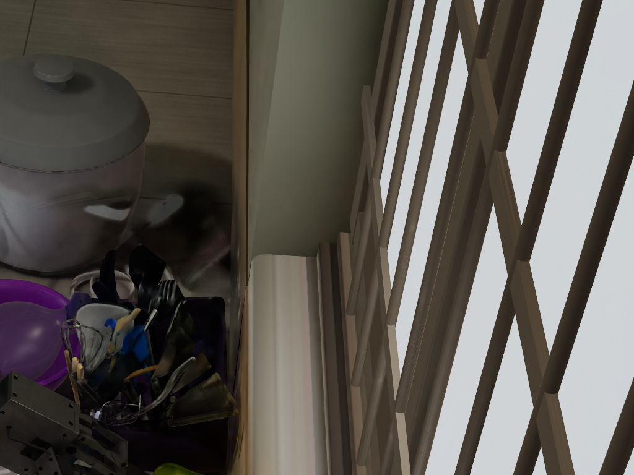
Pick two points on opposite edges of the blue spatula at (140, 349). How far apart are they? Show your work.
Actual size: about 3.0 cm
Endpoints: (140, 332), (140, 361)
Size in pixels = 361 - 332 = 29 px
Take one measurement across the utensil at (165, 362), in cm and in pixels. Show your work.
Actual size: about 6.5 cm
Endpoints: (151, 384), (186, 333)
Size in pixels = sqrt((186 - 151)^2 + (384 - 333)^2) = 62 px
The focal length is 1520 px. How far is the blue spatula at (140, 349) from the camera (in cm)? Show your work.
Distance = focal length * actual size / size in pixels = 1520 * 3.0 / 29 = 157.2 cm
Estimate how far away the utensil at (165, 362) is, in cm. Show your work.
Distance = focal length * actual size / size in pixels = 1520 * 6.5 / 62 = 159.4 cm
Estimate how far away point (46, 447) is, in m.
1.477
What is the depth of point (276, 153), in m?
1.454
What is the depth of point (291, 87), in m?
1.406
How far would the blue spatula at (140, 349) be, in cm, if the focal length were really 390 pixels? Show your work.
Distance = focal length * actual size / size in pixels = 390 * 3.0 / 29 = 40.3 cm
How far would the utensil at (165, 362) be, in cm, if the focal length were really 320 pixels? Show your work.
Distance = focal length * actual size / size in pixels = 320 * 6.5 / 62 = 33.5 cm
